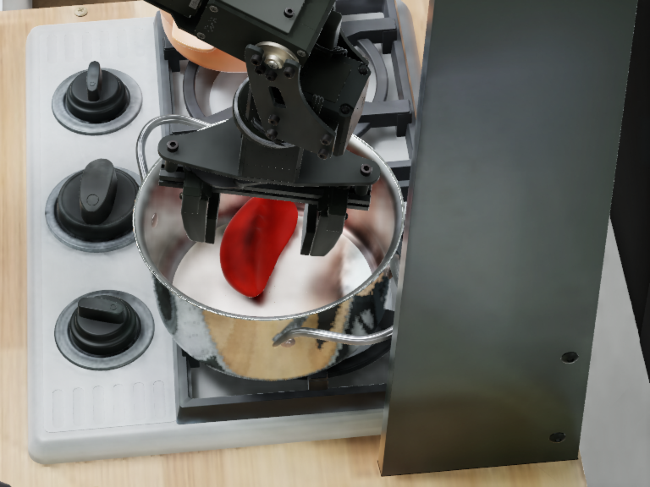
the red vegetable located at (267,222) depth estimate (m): 1.03
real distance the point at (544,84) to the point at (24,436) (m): 0.35
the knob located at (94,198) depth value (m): 1.06
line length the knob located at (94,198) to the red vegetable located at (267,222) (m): 0.09
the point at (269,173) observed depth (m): 0.94
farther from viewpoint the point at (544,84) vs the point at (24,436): point at (24,436)
